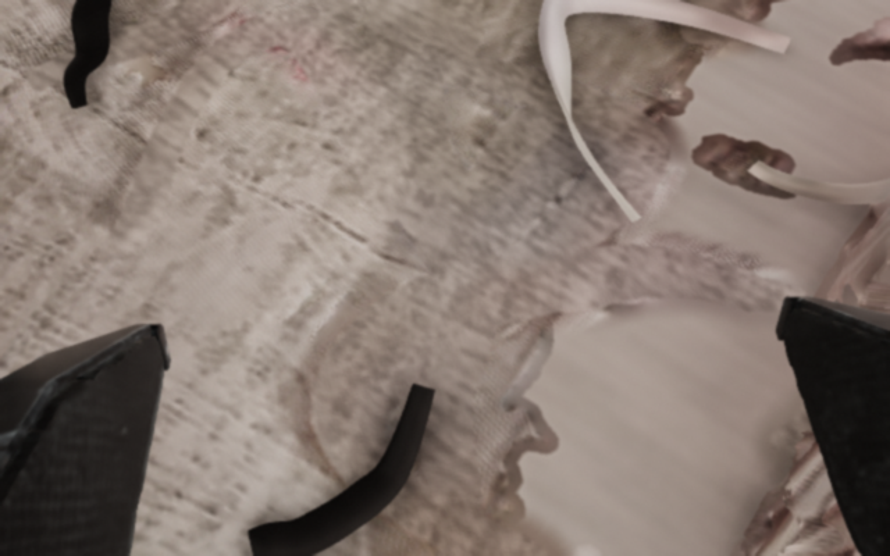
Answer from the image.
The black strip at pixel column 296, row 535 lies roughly seventeen centimetres from the fingertips.
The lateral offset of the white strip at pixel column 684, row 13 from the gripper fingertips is eleven centimetres to the right.
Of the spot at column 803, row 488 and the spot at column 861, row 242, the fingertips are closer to the spot at column 803, row 488.
